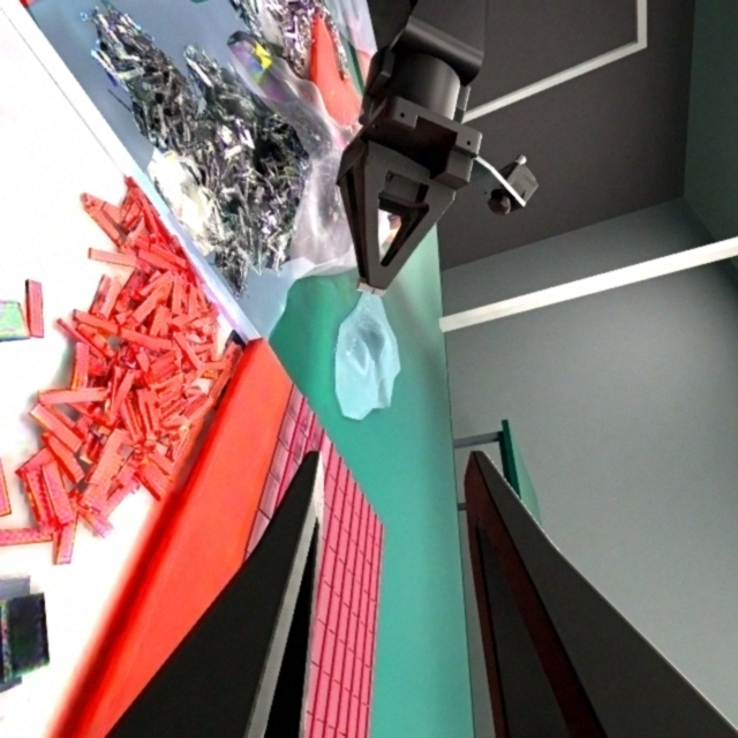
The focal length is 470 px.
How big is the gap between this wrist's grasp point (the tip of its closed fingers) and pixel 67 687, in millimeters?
209

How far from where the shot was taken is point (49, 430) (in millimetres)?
223

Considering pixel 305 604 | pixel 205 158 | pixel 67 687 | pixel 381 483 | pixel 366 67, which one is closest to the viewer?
pixel 305 604

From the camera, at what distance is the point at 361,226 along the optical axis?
30.9 centimetres

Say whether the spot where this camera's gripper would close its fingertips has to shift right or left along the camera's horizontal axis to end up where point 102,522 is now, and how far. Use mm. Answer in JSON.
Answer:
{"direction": "left", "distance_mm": 143}

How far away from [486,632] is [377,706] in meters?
0.501

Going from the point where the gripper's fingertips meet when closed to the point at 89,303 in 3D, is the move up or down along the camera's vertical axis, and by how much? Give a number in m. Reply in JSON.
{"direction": "up", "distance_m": 0.062}

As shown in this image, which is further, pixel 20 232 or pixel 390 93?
pixel 390 93

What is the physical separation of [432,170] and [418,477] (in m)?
0.611

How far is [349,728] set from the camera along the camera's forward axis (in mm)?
399

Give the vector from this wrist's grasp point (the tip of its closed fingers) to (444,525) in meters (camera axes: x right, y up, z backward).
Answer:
(0.141, -0.280, -0.794)

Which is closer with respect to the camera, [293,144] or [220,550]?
[220,550]

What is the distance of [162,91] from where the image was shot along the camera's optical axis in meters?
0.372

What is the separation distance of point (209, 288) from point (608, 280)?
1125 mm

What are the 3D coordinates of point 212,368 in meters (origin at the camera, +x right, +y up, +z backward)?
(-0.115, 0.000, -0.344)

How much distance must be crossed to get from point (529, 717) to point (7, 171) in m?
0.316

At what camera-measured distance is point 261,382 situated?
36.9 cm

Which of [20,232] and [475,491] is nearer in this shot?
[475,491]

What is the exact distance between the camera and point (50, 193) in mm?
262

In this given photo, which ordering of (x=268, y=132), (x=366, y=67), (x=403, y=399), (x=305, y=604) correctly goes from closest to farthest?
(x=305, y=604)
(x=268, y=132)
(x=403, y=399)
(x=366, y=67)

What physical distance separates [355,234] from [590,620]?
11.42 inches

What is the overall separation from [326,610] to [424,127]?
380 mm

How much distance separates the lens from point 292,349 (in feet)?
1.670

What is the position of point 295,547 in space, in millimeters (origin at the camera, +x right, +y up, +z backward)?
(-13, -32, -83)

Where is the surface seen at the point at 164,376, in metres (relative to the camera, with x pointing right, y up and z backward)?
(-0.128, -0.005, -0.292)

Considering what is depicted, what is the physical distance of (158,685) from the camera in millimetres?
60

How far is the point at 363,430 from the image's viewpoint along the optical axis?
2.111 feet
